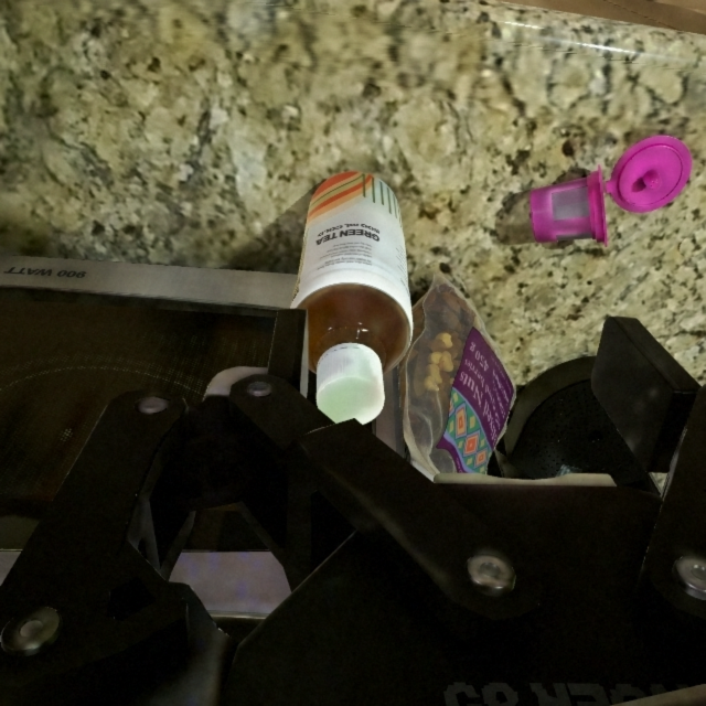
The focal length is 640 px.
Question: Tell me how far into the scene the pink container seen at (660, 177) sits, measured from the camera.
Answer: 41.8 centimetres

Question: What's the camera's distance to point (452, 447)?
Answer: 40.7 centimetres

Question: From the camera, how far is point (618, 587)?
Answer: 8.3 centimetres

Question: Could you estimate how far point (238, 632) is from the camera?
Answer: 23.9 centimetres

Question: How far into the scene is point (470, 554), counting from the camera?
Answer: 7.8 centimetres

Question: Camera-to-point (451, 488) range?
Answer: 9.9 centimetres

